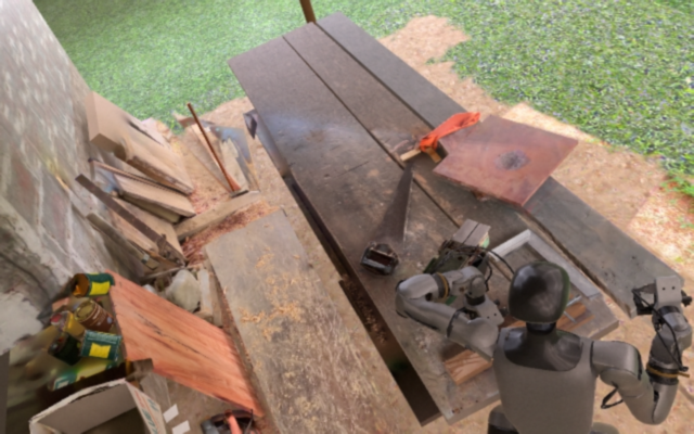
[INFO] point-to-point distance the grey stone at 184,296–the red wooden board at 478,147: 1.59 m.
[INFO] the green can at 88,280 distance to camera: 2.19 m.
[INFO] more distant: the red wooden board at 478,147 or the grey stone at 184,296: The grey stone.
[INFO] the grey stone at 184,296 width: 0.16 m.
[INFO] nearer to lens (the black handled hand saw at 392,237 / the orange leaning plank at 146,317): The black handled hand saw.
